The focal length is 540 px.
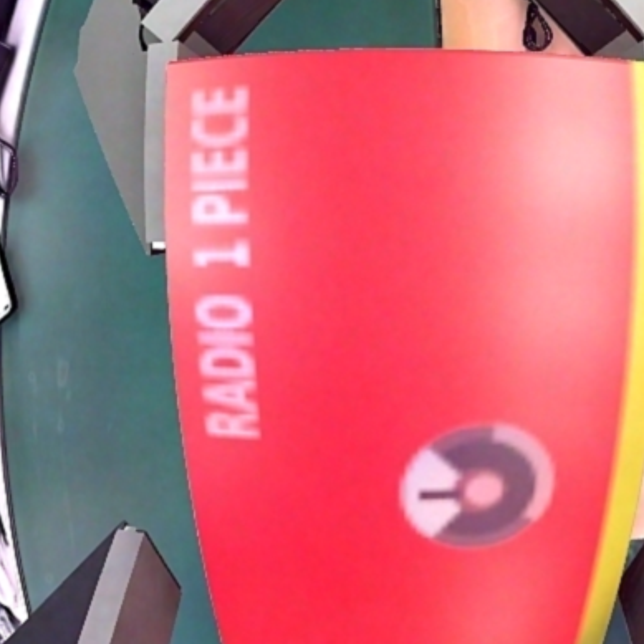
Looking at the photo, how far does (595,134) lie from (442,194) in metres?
0.026

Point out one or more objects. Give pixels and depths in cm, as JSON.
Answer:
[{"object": "red box", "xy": [457, 219], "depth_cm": 7.7}]

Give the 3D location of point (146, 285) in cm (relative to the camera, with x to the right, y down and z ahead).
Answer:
(-13.6, -2.6, 40.0)

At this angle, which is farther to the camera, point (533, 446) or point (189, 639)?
point (189, 639)

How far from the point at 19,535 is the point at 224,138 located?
53.4 cm

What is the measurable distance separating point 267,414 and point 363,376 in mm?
17

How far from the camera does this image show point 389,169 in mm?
77

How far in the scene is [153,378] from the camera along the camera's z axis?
1.305ft

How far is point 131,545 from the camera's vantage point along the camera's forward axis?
0.095 meters

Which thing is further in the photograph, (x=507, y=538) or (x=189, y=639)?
(x=189, y=639)

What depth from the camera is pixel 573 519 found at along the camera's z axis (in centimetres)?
8.6

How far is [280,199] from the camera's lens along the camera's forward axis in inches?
3.15

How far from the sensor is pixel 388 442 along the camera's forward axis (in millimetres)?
87

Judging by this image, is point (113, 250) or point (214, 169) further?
point (113, 250)

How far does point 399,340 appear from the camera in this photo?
8.3cm

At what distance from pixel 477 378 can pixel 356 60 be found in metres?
0.053

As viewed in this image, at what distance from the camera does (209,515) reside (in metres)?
0.094

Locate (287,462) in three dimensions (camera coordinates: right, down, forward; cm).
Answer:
(-0.6, 2.4, 9.0)
